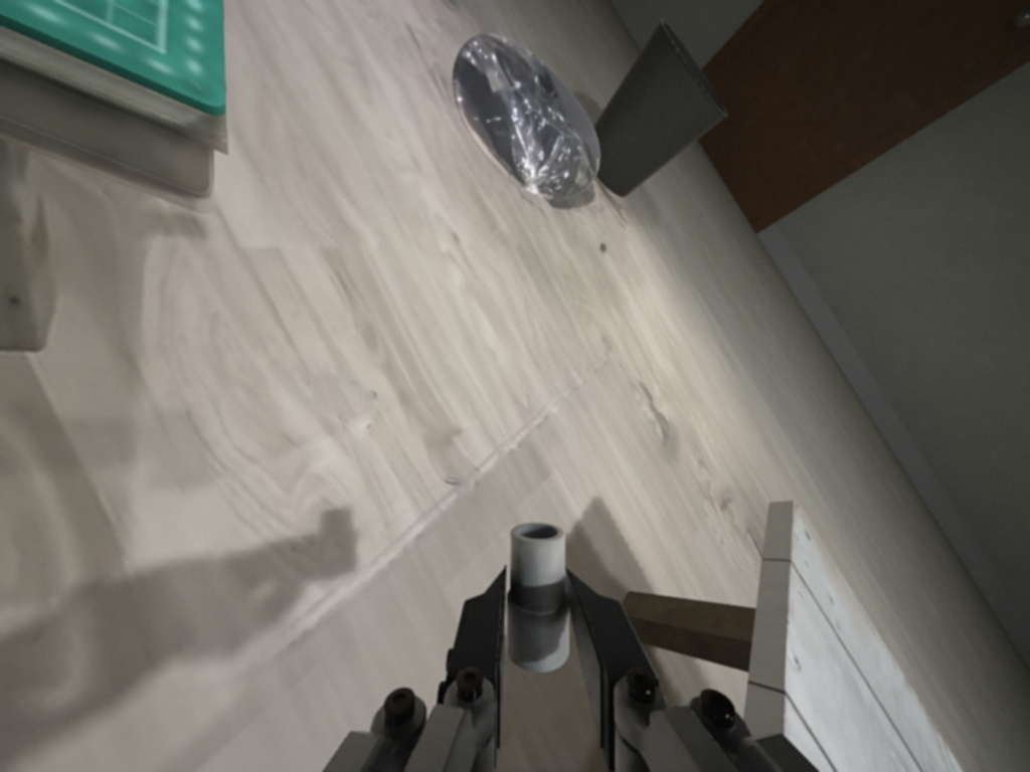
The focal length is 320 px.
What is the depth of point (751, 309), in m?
1.28
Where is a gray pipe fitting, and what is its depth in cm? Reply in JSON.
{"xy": [544, 597], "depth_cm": 11.1}
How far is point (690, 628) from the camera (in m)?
0.32
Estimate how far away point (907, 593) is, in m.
1.09
